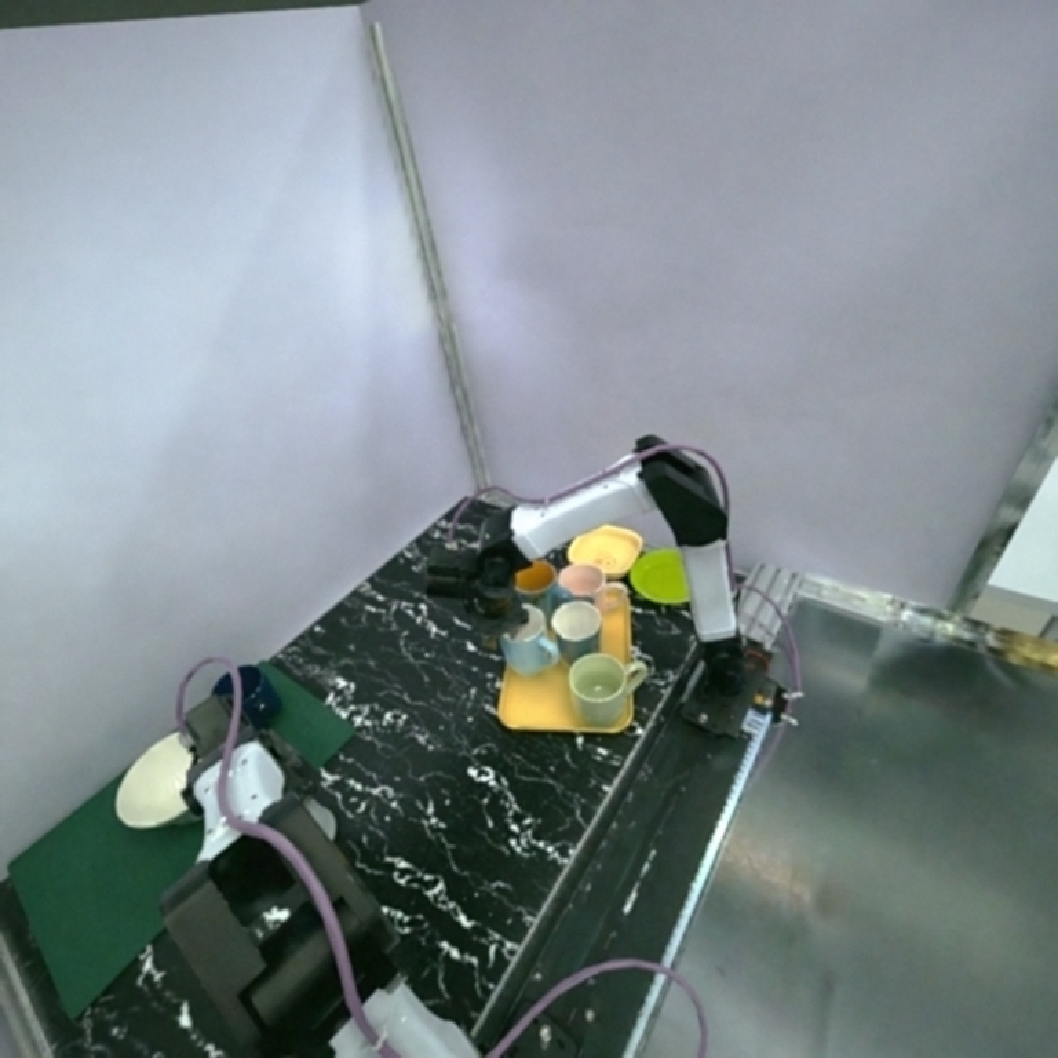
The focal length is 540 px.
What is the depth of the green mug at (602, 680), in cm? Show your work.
Actual size ~ 11.1 cm
Edges: (581, 720), (615, 658)
Size in pixels = sqrt((615 - 581)**2 + (720 - 658)**2) = 71 px
Depth = focal length * actual size / size in pixels = 540 * 11.1 / 71 = 84.4 cm
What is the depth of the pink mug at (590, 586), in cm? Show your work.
Actual size ~ 12.1 cm
Edges: (564, 568), (617, 604)
Size in pixels = sqrt((617 - 564)**2 + (604 - 568)**2) = 64 px
Depth = focal length * actual size / size in pixels = 540 * 12.1 / 64 = 102.1 cm
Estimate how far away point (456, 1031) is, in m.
0.473
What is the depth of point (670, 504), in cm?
60.8
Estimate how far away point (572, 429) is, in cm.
121.8
